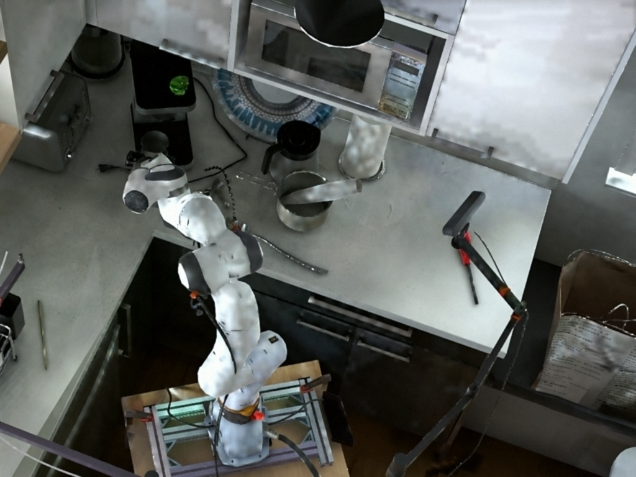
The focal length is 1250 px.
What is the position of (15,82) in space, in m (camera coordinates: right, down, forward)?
(-0.762, -0.393, 3.151)

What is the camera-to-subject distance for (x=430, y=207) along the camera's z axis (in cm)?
395.1

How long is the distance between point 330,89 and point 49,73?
76.4cm

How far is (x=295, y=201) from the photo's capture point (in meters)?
3.842

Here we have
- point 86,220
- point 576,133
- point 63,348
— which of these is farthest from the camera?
point 86,220

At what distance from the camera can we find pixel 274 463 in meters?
3.595

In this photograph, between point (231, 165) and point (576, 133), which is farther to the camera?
point (231, 165)

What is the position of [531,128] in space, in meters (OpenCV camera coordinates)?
(0.564, -0.290, 3.308)

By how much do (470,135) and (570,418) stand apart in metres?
1.312

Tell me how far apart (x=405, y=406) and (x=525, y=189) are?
2.771ft

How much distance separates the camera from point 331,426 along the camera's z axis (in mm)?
3670

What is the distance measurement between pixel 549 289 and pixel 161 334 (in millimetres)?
1366

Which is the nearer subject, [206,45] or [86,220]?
[206,45]

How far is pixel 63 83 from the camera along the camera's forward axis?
3796 millimetres

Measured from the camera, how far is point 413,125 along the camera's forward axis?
346.0 cm

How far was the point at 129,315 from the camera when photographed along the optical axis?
377.5 cm

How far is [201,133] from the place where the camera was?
4.003 metres

